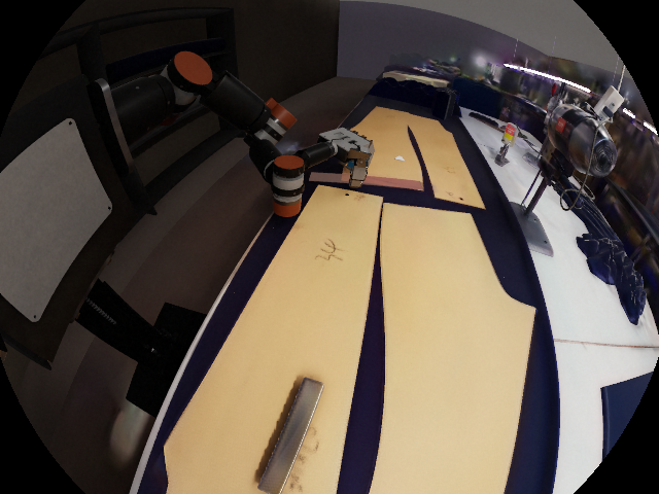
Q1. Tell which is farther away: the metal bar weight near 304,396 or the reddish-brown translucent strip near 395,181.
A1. reddish-brown translucent strip

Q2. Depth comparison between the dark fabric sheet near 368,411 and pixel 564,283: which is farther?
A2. pixel 564,283

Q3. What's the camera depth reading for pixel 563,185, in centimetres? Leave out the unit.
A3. 42.7

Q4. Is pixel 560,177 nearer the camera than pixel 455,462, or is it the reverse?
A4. pixel 455,462

